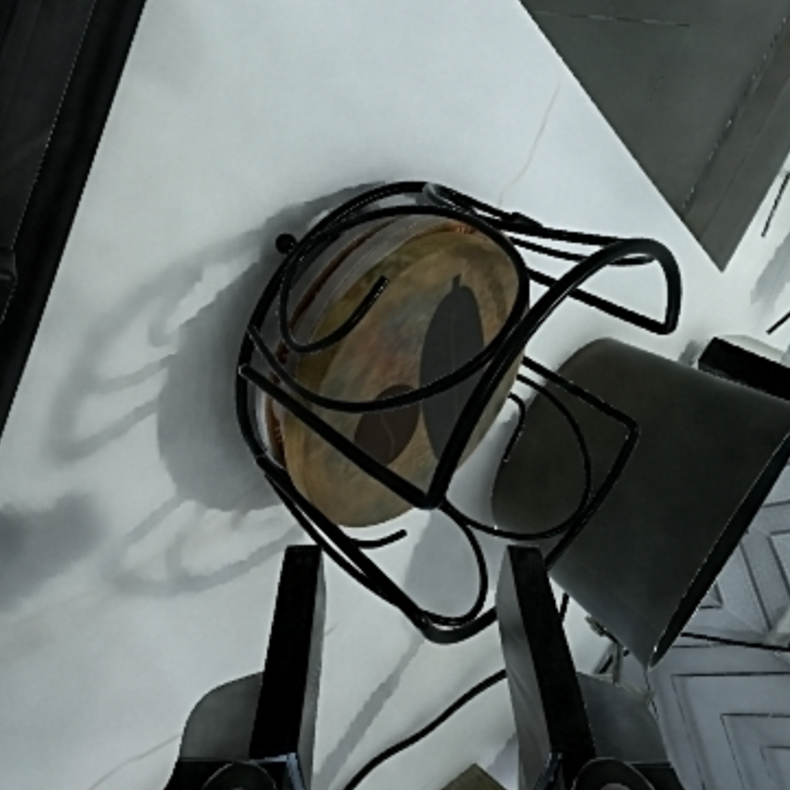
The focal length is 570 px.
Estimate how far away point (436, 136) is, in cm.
18.4
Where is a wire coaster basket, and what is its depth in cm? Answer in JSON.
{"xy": [500, 346], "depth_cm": 10.9}
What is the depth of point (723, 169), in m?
0.531
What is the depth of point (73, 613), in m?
0.167
